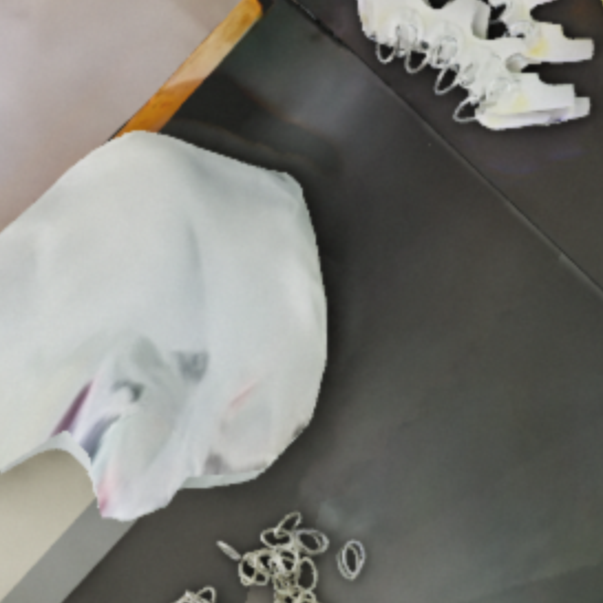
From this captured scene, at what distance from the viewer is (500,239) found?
464.4 centimetres

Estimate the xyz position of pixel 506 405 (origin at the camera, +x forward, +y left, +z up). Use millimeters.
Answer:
(4622, -177, -89)

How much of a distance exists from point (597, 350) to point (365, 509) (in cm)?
24.2

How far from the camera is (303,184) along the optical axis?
4.67 m

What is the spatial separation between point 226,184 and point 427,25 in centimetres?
22.5

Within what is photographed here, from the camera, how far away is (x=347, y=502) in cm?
462.2

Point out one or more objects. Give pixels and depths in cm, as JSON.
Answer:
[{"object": "whitish plastic bag", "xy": [171, 286], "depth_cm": 459.6}]

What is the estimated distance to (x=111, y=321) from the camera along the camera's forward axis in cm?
458.3

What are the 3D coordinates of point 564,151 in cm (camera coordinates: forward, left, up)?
(464.9, -22.8, 13.0)

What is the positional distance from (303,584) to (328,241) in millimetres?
299

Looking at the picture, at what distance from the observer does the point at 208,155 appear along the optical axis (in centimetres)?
464.4

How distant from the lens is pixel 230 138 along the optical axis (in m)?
4.68

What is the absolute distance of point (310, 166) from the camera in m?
4.67

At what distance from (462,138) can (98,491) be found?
450 mm

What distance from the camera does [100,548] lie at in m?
4.63
